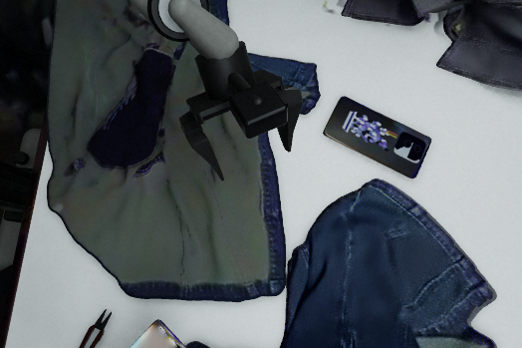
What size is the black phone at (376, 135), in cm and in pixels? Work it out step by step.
Physical size ≈ 16.3 cm
Opposite edges: (331, 113), (424, 160)
Size in the image = √((424 − 331)² + (160 − 113)²) = 104 px
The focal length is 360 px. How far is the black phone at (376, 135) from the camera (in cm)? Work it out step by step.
Distance = focal length × physical size / size in the image = 360 × 16.3 / 104 = 56.4 cm
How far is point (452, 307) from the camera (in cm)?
51.8
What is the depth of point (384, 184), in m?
0.560
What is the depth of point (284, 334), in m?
0.511
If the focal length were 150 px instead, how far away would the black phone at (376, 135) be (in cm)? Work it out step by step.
Distance = focal length × physical size / size in the image = 150 × 16.3 / 104 = 23.5 cm
